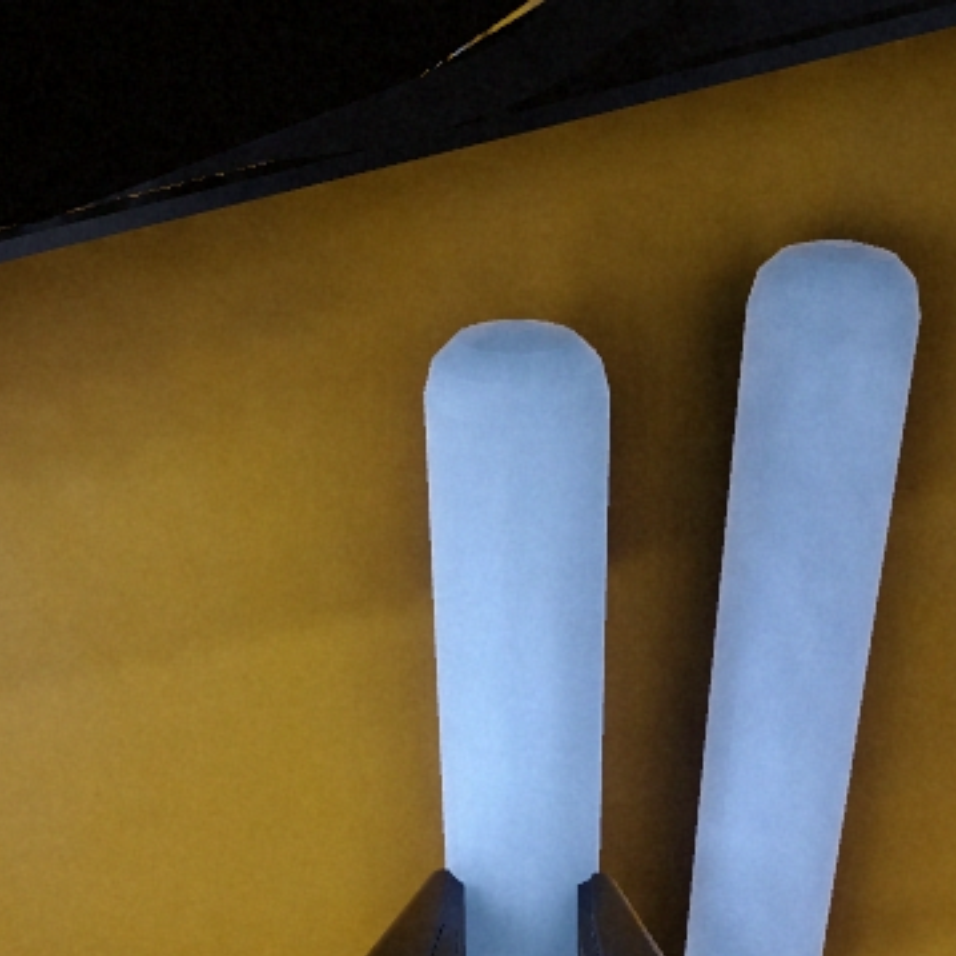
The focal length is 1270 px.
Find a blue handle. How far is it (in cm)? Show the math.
Location: (829, 414)
Opposite edges: (713, 644), (865, 667)
Span in pixels = √((865 - 713)² + (667 - 644)²) = 154 px
Real span ≈ 1.3 cm
Distance = focal length × real span / span in pixels = 1270 × 1.3 / 154 = 10.7 cm
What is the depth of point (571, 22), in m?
0.065
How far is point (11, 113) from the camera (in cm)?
2.0
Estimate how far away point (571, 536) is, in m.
0.093
